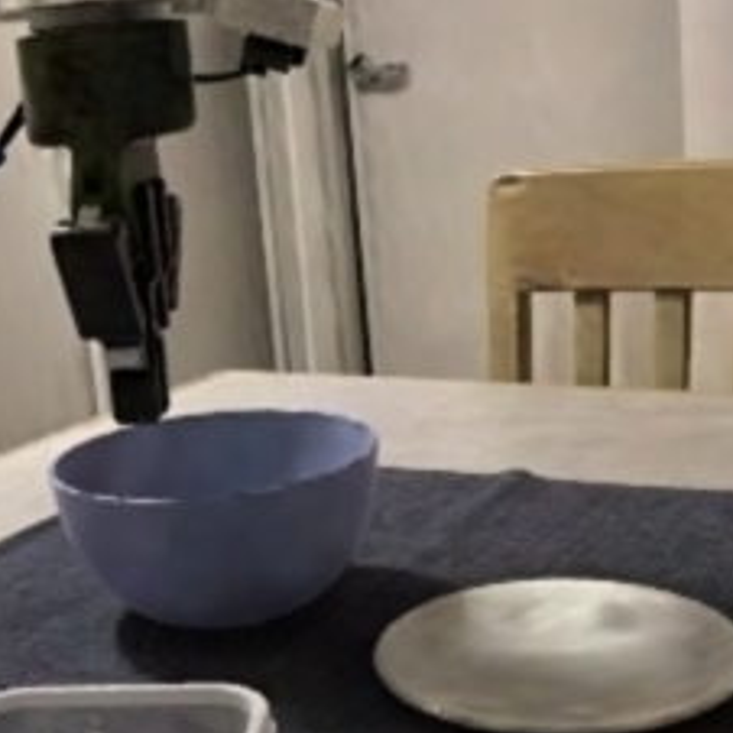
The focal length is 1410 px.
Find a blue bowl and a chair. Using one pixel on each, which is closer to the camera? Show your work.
Blue bowl: pixel (209, 536), depth ≈ 57.4 cm
Chair: pixel (598, 241), depth ≈ 111.7 cm
Compare the depths: 57.4 < 111.7
Closer: blue bowl
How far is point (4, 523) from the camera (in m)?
0.83
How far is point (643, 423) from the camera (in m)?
0.89
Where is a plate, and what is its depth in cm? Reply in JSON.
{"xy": [624, 676], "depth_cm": 52.9}
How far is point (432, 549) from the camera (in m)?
0.70
